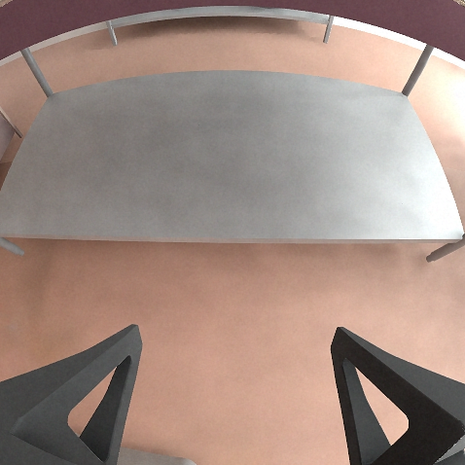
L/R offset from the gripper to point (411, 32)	10.5 centimetres to the right
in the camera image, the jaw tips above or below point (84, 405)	Above
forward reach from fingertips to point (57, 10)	4.0 centimetres
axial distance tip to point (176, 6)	5.2 centimetres
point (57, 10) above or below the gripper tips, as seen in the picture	Above
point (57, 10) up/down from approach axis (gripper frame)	17.2 centimetres up
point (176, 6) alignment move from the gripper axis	3.3 centimetres to the left, then 16.0 centimetres up
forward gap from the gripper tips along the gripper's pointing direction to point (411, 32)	5.1 centimetres
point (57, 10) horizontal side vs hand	Left
